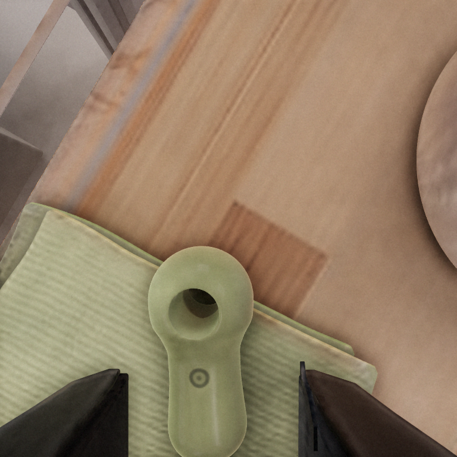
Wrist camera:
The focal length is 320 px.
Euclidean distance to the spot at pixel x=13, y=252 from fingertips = 6.7 centimetres
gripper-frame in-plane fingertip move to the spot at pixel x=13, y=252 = left by 5.4 centimetres, up by 3.6 centimetres
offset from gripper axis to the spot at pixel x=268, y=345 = right by 1.4 centimetres, up by 1.2 centimetres
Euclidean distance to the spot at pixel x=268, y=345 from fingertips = 2.2 centimetres
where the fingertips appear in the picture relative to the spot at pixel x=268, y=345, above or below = below
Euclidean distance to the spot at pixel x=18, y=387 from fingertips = 5.2 centimetres
